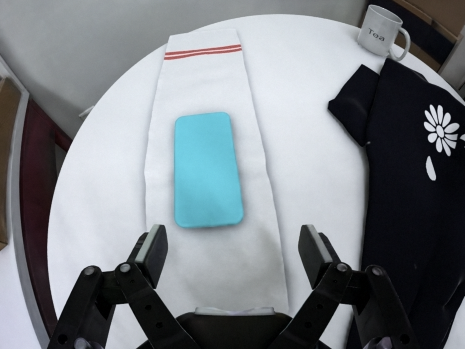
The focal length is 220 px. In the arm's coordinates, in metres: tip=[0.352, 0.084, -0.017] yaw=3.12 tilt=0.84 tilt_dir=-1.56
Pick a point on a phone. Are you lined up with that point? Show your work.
Phone: at (215, 187)
Where the gripper would land if it went straight down: (235, 241)
Error right in the picture ≈ -0.021 m
Error up in the picture ≈ 0.054 m
Picture right, in the arm's axes = (cos(yaw), sin(yaw)) = (cos(3.12), sin(3.12)) = (-1.000, 0.022)
Picture up, in the arm's axes = (-sin(yaw), cos(yaw)) = (-0.022, -1.000)
Move = error right × picture right + error up × picture up = -0.021 × (-1.000, 0.022) + 0.054 × (-0.022, -1.000) = (0.020, -0.054) m
Target = tip + move = (0.352, 0.084) + (0.020, -0.054) = (0.372, 0.030) m
Distance to move = √(0.020² + (-0.054)²) = 0.058 m
Lined up (within 0.02 m)? 0.058 ≥ 0.02, so no
